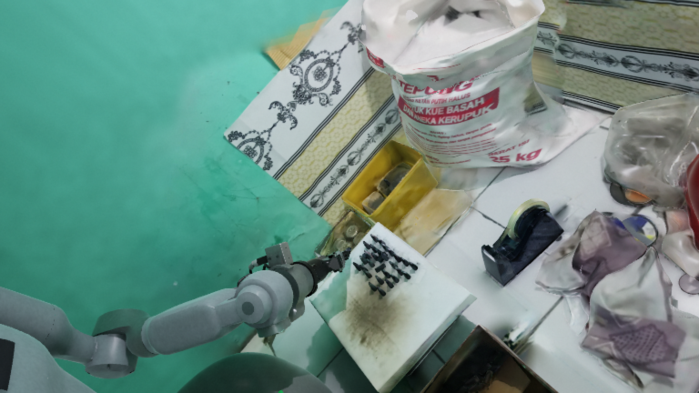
Tell me how far into the scene the brown cardboard box @ (x=517, y=377) sits, measured from the camera. Tell me briefly. Seen from the camera, the brown cardboard box @ (x=517, y=377) lies at a depth of 0.781 m.
Tell me how far into the scene the surface at (x=492, y=17) sits, measured from the camera. Tell me briefly. Seen from the camera, the surface at (x=492, y=17) lies at a depth of 1.011 m.
Tell me how far into the scene the black tape dispenser @ (x=512, y=256) sits, measured from the camera. Tell me briefly. Seen from the camera, the black tape dispenser @ (x=512, y=256) lies at a depth of 0.927 m.
Tell me how far into the scene the yellow plastic box @ (x=416, y=178) sits, measured from the camera. Tell me briefly. Seen from the camera, the yellow plastic box @ (x=416, y=178) lies at a depth of 1.172 m.
Tell me how far into the scene the surface at (x=374, y=325) sits, measured from the camera. Tell me briefly. Seen from the camera, the surface at (x=374, y=325) lies at a depth of 0.934 m.
Tell me how far into the scene the surface at (x=480, y=157) sits, measured from the camera. Tell me briefly. Seen from the camera, the surface at (x=480, y=157) lies at a depth of 1.082 m.
depth of the surface at (x=351, y=235)
Tell me briefly. In camera coordinates, the surface at (x=351, y=235) has a depth of 1.233 m.
